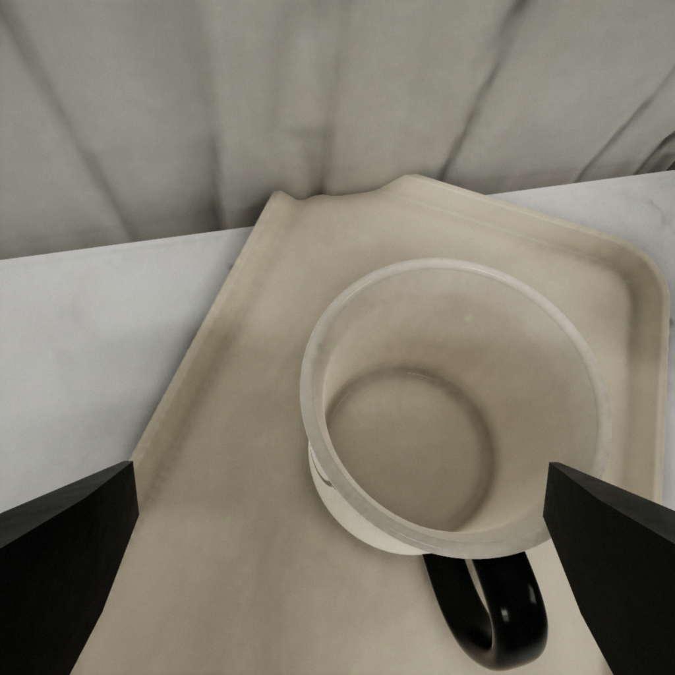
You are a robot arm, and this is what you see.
<question>From the wrist camera view, is the surface at (255, 51) on the gripper's left side?
[1] Yes [2] No</question>
<answer>[1] Yes</answer>
<question>From the wrist camera view, is the cream mug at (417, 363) on the gripper's left side?
[1] Yes [2] No</question>
<answer>[2] No</answer>
<question>Distance from the jaw tips to the cream mug along the approach axis?
[1] 4.5 in [2] 2.3 in</question>
<answer>[1] 4.5 in</answer>
<question>Sideways move to line up with the surface at (358, 298), please. Measure in inches.</question>
<answer>Right 0.2 in</answer>
<question>Give the distance from the end effector fingertips to the surface at (327, 662).
[1] 2.6 in [2] 4.3 in</question>
<answer>[2] 4.3 in</answer>
<question>What is the depth gap between the gripper fingertips and the surface at (358, 298), along the approach direction only?
[1] 2.5 in [2] 1.3 in [3] 5.0 in [4] 10.0 in</question>
<answer>[1] 2.5 in</answer>
<question>How much further along its pointing direction must the tool tip go to reach the level of the surface at (255, 51)?
[1] 4.5 in [2] 2.0 in [3] 3.0 in</question>
<answer>[1] 4.5 in</answer>
